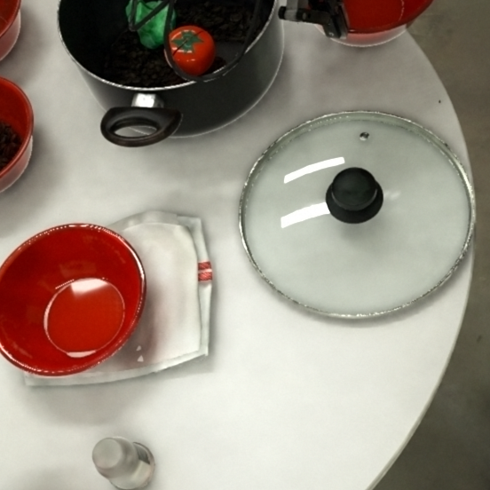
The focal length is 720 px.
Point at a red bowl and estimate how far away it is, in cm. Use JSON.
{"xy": [122, 300], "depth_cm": 76.2}
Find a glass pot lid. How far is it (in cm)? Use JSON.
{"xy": [363, 190], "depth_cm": 71.5}
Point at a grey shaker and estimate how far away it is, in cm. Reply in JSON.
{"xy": [128, 458], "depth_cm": 64.2}
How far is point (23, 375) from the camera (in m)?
0.75
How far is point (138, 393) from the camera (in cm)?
72.8
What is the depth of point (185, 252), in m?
0.75
